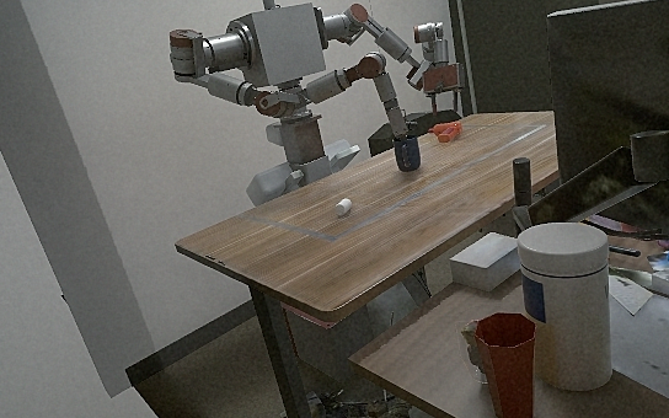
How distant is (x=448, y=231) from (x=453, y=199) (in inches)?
8.00

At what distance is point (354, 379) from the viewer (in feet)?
6.632

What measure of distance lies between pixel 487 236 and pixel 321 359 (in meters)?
1.106

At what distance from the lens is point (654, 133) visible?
0.620m

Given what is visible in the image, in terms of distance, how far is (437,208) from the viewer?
123.4cm

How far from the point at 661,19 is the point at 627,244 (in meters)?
0.548

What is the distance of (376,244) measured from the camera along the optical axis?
1104 mm

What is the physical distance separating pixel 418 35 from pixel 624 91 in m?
1.217

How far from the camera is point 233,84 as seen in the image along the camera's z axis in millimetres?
1579

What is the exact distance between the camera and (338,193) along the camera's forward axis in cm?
153.2

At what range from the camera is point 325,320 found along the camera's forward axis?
2.894 ft

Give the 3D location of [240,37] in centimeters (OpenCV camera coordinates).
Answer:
(-33.7, -61.2, 172.2)

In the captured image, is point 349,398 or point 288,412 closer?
point 288,412

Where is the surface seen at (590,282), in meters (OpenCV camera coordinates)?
(0.329, 0.094, 0.638)

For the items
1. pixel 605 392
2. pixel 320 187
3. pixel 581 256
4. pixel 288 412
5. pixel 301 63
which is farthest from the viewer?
pixel 301 63

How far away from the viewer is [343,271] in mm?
1010

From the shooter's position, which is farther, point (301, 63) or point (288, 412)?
point (301, 63)
